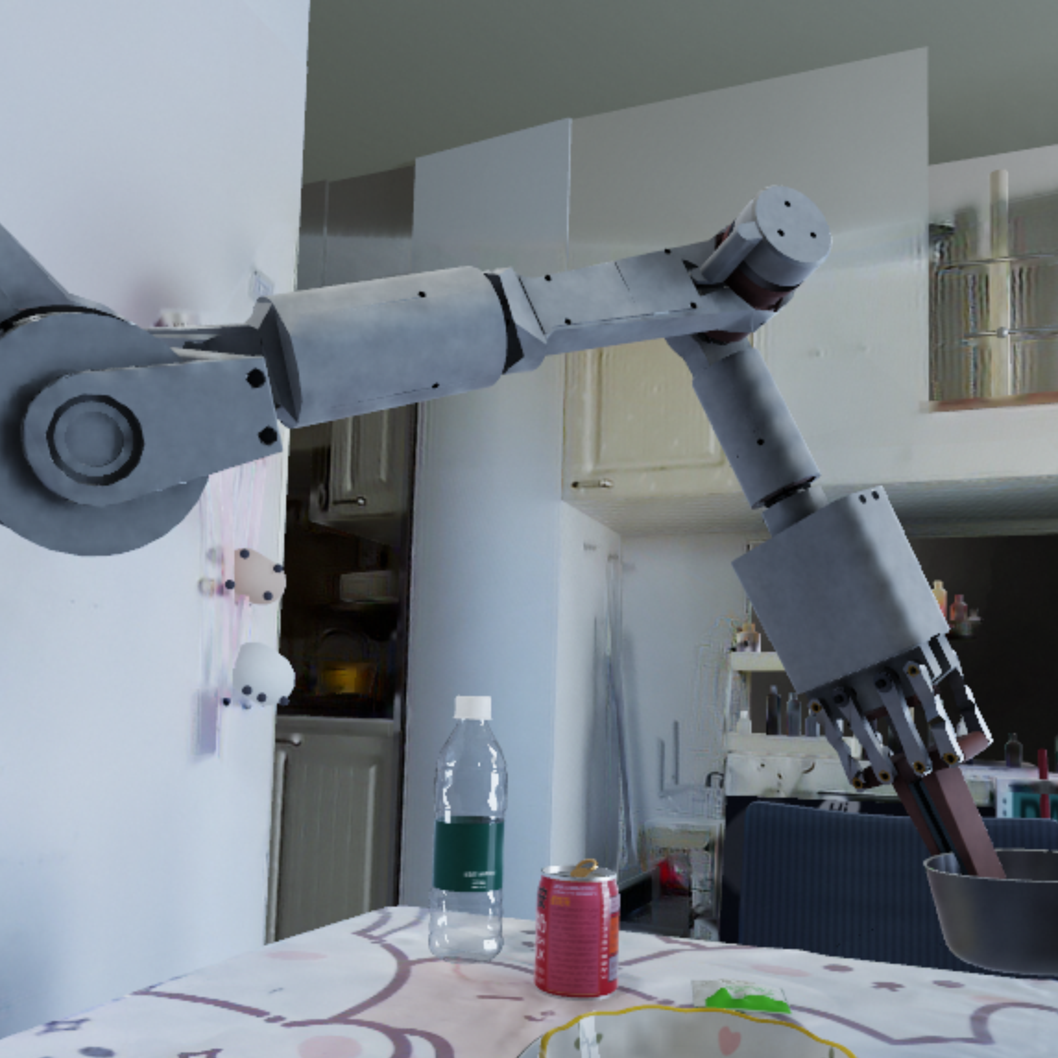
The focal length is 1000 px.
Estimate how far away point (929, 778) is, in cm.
49.8
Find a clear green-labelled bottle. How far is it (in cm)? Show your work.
Position in the image: (475, 796)
Edges: (465, 963), (471, 718)
Span in the image = sqrt((471 - 465)**2 + (963 - 718)**2) = 245 px
True span ~ 20.2 cm
Distance = focal length * true span / span in the image = 1000 * 20.2 / 245 = 82.4 cm
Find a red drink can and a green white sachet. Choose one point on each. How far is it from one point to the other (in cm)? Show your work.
Red drink can: at (578, 931), depth ~ 74.0 cm
Green white sachet: at (724, 994), depth ~ 73.5 cm
Gap across the image ~ 11.6 cm
Depth gap = 74.0 - 73.5 = 0.5 cm
Distance = sqrt(gap across the image**2 + depth gap**2) = sqrt(11.6**2 + 0.5**2) = 11.6 cm
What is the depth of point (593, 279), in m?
0.47
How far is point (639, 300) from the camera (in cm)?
47.2
